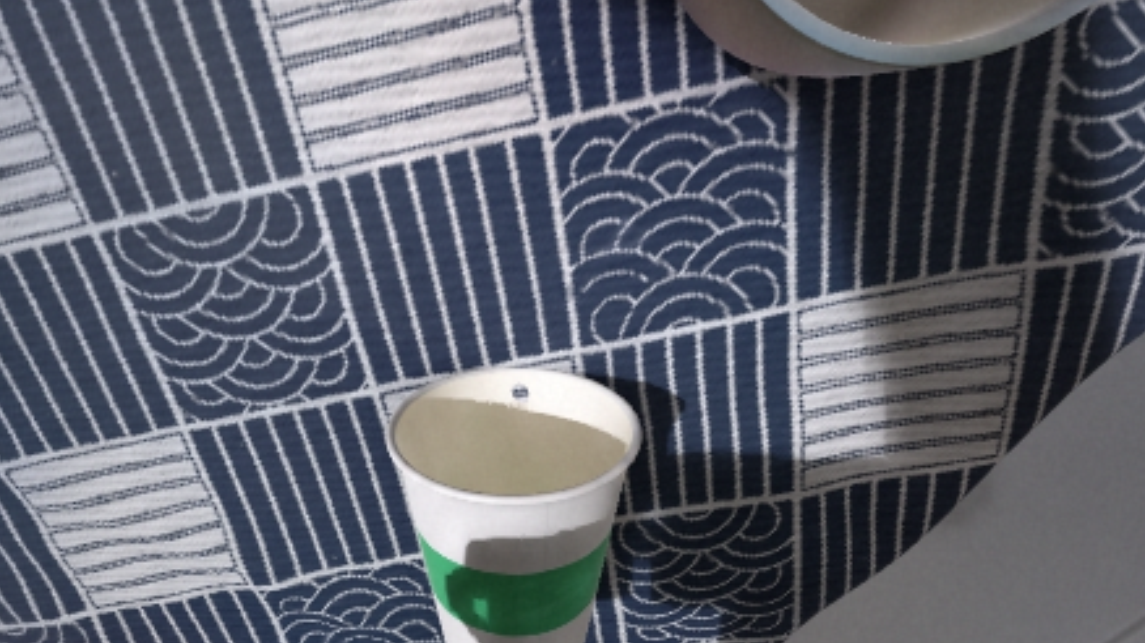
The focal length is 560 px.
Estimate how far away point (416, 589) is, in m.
0.244
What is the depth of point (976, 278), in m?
0.193
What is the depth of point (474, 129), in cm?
17.7
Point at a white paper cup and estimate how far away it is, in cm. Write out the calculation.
Pixel: (518, 599)
Edge pixels: (423, 551), (619, 493)
Size in pixels = √((619 - 423)² + (551 - 493)²) = 204 px
Real size ≈ 6.1 cm
Distance = focal length × real size / size in pixels = 560 × 6.1 / 204 = 16.7 cm
